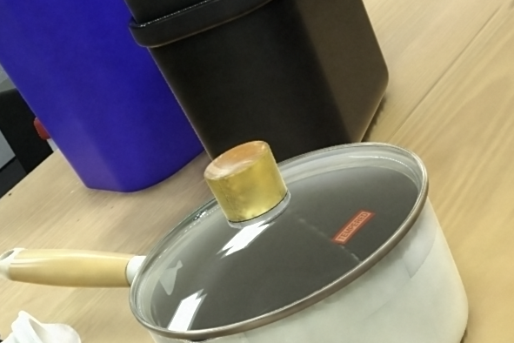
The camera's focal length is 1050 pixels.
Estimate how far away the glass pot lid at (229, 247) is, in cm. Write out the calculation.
Actual span ≈ 17.0 cm
Edges: (128, 298), (416, 154)
Span in the image = √((416 − 128)² + (298 − 154)²) = 322 px
Depth = focal length × actual span ÷ span in the image = 1050 × 17.0 ÷ 322 = 55.4 cm
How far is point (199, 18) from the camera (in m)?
0.710
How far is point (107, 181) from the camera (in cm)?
98.2
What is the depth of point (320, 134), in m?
0.746
